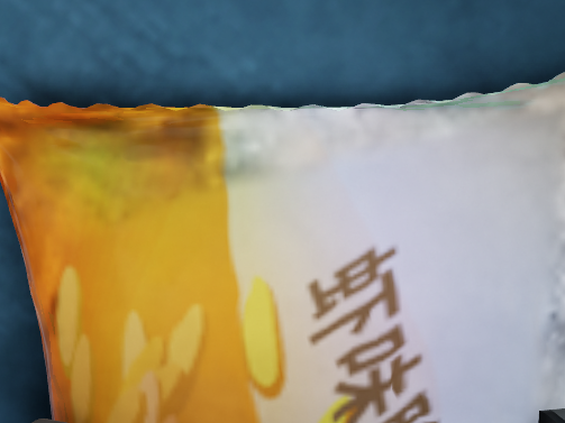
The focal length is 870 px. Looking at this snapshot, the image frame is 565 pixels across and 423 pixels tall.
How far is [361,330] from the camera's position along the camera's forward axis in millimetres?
123

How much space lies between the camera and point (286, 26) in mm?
139

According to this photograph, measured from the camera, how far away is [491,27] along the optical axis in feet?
0.453

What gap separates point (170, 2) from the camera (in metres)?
0.140

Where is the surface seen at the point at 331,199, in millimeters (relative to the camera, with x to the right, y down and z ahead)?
(7, -2, 126)

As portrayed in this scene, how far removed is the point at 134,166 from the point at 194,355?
1.16 inches

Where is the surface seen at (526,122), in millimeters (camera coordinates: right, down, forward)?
(37, -14, 131)

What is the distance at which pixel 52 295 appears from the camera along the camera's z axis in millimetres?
133

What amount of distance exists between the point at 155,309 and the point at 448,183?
4.7 centimetres

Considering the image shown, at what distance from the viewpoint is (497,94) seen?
128 millimetres

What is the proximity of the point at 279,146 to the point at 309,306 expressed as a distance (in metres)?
0.024

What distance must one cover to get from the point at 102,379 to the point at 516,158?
7.0 centimetres

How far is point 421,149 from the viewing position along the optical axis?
0.129 m

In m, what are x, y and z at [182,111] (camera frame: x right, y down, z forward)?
(-0.015, -0.015, 0.127)

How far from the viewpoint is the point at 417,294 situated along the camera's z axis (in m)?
0.126

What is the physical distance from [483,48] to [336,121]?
30 millimetres

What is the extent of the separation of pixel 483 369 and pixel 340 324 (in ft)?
0.078

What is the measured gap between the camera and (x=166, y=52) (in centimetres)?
14.1
